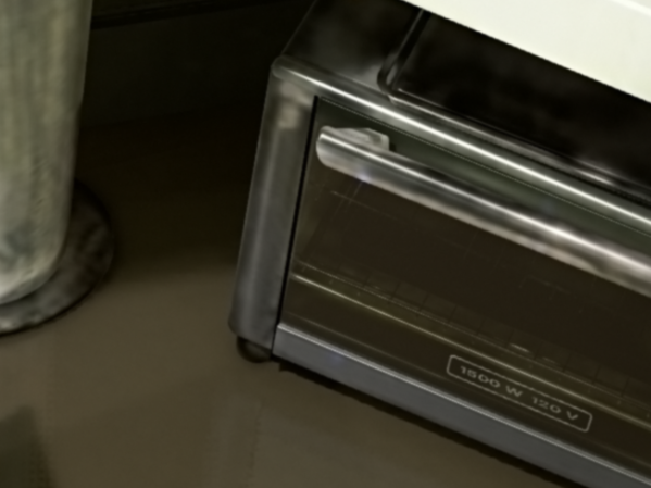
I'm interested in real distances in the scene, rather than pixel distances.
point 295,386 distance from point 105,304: 15 centimetres
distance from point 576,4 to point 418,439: 50 centimetres
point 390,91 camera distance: 168 centimetres
